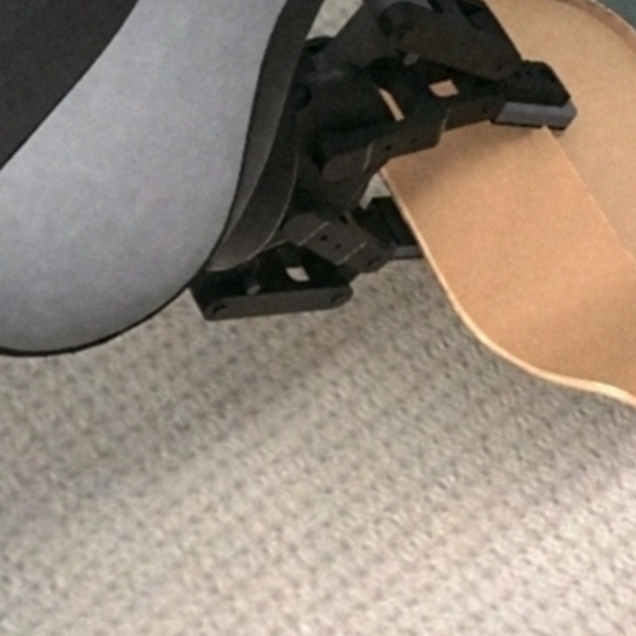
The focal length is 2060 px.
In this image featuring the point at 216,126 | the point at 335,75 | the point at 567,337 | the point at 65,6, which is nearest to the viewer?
the point at 65,6

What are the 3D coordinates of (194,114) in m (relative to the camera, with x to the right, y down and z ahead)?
(-0.025, -0.040, 0.412)

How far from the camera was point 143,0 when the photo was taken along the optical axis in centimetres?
39.1

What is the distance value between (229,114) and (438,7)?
219 mm

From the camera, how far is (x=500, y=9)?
73.8 centimetres

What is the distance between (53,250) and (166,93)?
39 millimetres

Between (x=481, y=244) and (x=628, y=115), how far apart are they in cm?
9.0

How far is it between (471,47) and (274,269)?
0.370 ft

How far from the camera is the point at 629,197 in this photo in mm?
695

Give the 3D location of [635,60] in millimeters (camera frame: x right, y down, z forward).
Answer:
(119, -97, 774)

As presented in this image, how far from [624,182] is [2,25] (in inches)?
13.78

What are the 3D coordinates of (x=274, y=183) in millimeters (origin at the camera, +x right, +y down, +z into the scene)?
(-13, -39, 601)

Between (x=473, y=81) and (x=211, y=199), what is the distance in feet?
0.777

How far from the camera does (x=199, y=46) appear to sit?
403 mm

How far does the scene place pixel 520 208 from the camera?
2.233 feet

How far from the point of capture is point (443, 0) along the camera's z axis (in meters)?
0.629

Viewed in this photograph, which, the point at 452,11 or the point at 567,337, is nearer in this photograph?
the point at 452,11

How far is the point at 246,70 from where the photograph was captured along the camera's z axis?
415 mm

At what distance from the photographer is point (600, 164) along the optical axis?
27.51 inches

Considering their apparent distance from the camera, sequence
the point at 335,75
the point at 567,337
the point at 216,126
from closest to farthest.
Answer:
1. the point at 216,126
2. the point at 335,75
3. the point at 567,337

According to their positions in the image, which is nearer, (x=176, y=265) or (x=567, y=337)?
(x=176, y=265)

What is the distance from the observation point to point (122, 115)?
40.2cm

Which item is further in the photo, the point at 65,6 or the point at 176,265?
the point at 176,265
